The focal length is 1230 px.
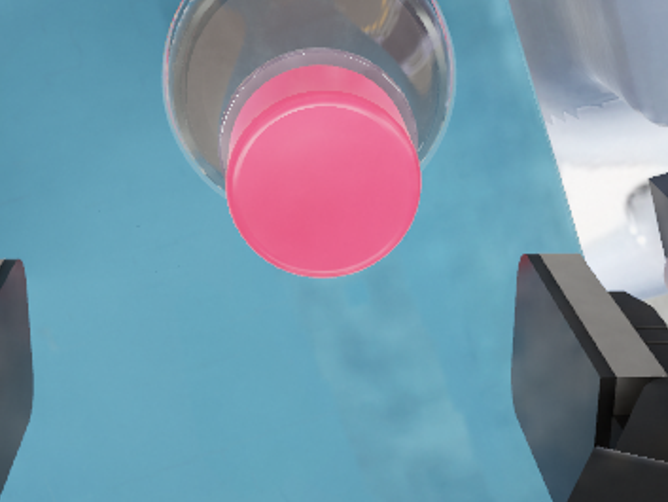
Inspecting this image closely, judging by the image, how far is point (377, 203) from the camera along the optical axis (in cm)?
18.8

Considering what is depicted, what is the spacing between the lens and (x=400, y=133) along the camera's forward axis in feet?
0.609

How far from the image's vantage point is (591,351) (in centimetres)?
12.6

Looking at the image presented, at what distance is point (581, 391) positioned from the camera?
12.7 centimetres

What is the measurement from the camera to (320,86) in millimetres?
187

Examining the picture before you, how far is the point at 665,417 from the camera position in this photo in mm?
111

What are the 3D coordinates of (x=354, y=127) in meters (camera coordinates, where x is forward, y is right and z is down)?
(0.184, 0.003, -0.018)

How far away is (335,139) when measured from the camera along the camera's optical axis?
0.185 metres

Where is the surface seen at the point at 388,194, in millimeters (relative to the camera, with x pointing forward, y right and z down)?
(188, 8, -9)

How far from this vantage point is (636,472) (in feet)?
0.302

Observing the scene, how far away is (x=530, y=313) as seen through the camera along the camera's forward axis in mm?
149
